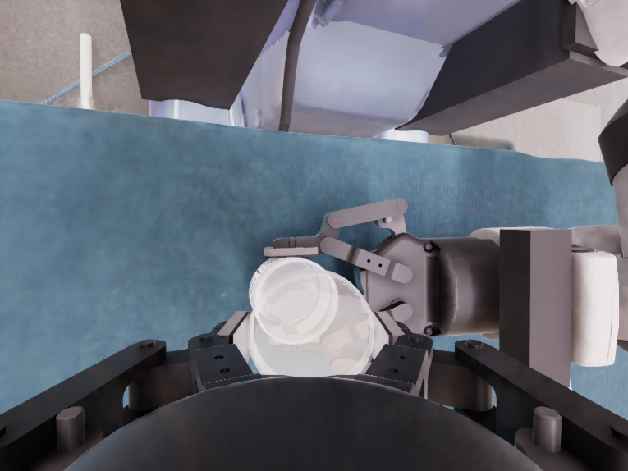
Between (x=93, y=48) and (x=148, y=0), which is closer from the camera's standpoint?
(x=148, y=0)

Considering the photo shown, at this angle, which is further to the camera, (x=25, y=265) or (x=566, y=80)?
(x=566, y=80)

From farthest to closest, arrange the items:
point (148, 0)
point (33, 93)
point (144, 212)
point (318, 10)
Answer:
point (33, 93)
point (318, 10)
point (148, 0)
point (144, 212)

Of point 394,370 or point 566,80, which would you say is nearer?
point 394,370

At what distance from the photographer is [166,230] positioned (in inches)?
9.21

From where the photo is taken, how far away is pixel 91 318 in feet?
0.714

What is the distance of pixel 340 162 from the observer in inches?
11.32

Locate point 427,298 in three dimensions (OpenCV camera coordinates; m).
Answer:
(0.084, 0.047, 0.245)

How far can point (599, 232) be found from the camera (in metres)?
0.253

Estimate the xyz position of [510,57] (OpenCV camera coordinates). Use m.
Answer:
(0.288, -0.261, 0.484)

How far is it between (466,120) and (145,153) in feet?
2.083

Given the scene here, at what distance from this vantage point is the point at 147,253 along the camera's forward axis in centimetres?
23.0

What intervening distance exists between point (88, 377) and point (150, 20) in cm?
36.2

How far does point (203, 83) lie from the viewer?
1.562 ft

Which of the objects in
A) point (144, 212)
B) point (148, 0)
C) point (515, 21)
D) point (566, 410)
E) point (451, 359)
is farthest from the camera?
point (515, 21)

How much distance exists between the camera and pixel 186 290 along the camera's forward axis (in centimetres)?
24.1

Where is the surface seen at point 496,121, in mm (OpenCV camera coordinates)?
(786, -494, 1425)

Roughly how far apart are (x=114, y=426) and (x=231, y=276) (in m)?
0.166

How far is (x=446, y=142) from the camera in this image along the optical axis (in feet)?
4.317

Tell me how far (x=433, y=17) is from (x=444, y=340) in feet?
1.226

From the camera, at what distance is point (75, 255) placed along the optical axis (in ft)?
0.699

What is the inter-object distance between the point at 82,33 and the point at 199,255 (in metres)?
0.925

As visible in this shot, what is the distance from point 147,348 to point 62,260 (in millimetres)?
148
